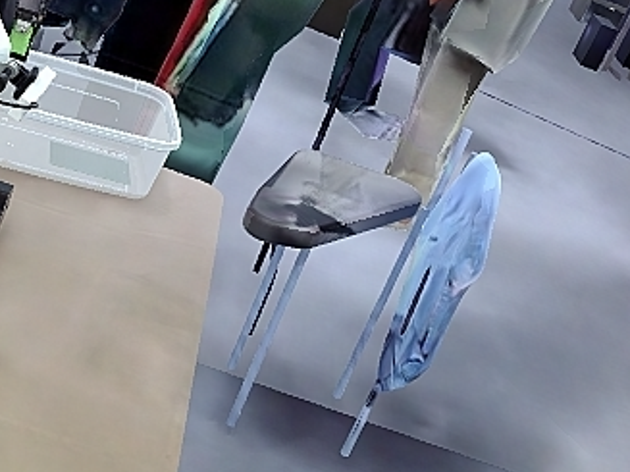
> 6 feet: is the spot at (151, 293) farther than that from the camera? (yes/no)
no
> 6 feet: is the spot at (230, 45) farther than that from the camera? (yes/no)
yes
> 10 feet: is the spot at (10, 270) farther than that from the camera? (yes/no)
no
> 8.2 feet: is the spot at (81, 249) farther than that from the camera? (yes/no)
no
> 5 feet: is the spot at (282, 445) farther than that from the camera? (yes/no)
yes
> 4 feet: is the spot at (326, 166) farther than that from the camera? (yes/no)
yes
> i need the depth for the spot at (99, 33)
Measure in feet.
Roughly 9.0 feet.
